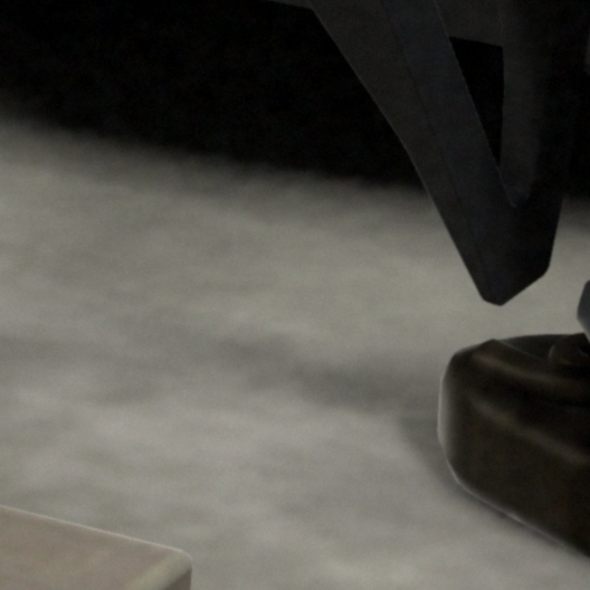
The range from the camera to the point at column 368, row 38 is five hundred thirty-five millimetres.
The point at column 27, row 517 has a depth from the camera of two hundred ninety-four millimetres.
The camera depth at the point at column 532, row 142 is five hundred sixty-seven millimetres.
Straight-line distance, the point at column 532, row 142 to the point at column 363, row 55: forty millimetres.
